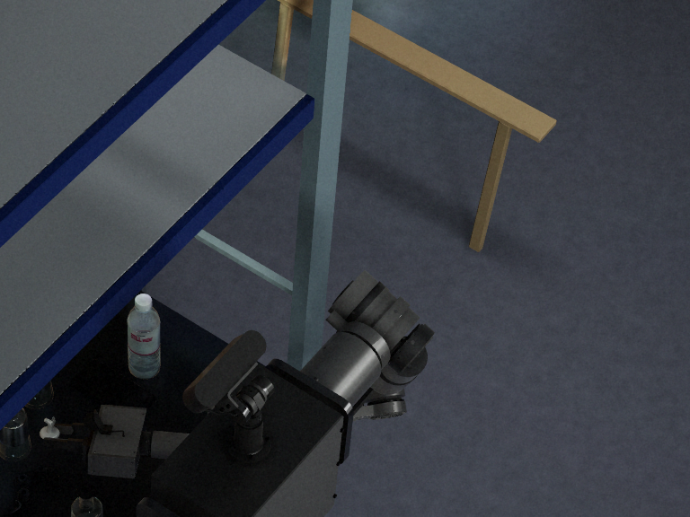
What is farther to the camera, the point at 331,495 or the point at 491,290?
the point at 491,290

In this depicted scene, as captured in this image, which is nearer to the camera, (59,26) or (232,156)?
(59,26)

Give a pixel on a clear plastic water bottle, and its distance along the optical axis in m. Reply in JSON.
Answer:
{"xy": [144, 334], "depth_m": 4.439}

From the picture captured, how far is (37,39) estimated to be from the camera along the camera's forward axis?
11.318 ft

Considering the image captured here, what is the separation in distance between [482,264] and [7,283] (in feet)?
7.430

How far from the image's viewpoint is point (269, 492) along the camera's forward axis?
11.816ft

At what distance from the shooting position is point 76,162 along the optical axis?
3.331 meters

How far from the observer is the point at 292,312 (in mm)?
4422

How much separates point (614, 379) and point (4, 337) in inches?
89.90

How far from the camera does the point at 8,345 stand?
3595 mm

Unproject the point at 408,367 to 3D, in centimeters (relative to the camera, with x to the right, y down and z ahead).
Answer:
(10.7, 18.4, 399.8)

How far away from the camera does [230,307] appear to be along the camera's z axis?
5635 millimetres

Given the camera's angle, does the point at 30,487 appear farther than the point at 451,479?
No

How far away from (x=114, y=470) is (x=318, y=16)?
90.2cm

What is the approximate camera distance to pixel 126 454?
13.563ft

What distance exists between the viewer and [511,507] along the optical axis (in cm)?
532.3

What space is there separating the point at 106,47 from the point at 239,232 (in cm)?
235.0

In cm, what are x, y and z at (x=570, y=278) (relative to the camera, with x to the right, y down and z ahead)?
(54.6, 4.9, 575.5)
